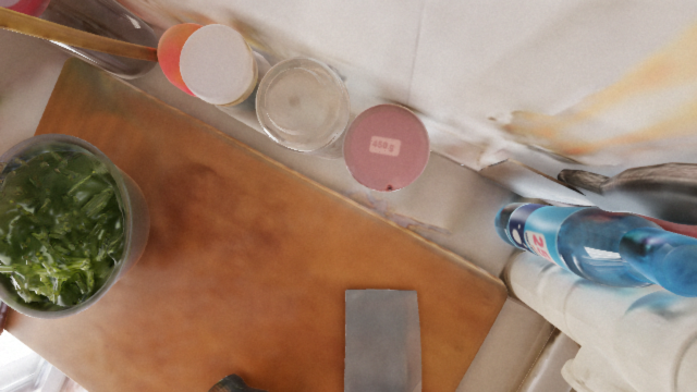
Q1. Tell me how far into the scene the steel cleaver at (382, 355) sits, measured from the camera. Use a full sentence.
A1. The steel cleaver at (382, 355) appears at a camera distance of 14.6 inches.

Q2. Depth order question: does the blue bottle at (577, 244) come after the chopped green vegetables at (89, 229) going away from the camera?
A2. No

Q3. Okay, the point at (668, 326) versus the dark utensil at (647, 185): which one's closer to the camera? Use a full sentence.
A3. Comparing the point at (668, 326) with the dark utensil at (647, 185), the nearer to the camera is the dark utensil at (647, 185).

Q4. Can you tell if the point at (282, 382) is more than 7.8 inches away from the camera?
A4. Yes

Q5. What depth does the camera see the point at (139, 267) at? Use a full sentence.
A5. Looking through the camera, the point at (139, 267) is about 17.1 inches away.

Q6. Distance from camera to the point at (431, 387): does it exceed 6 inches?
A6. Yes

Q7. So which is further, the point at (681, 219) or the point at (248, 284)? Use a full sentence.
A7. Between the point at (681, 219) and the point at (248, 284), the object deeper in the scene is the point at (248, 284).

